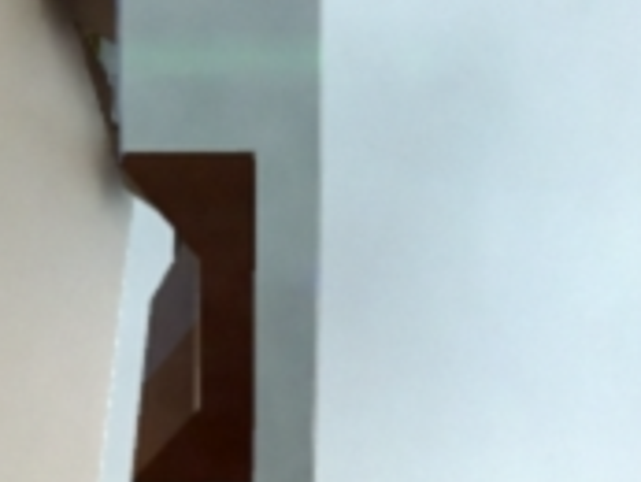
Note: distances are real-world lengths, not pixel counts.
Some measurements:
**how far apart the spot at [272, 53] and the spot at [90, 94]
Roughly is fine.**
0.36 metres.

**Which of the spot at [231, 250] and the spot at [168, 287] is the camera farther from?**
The spot at [168, 287].

**Is it the spot at [153, 313] or the spot at [187, 135] that's farther from the camera?**
The spot at [153, 313].

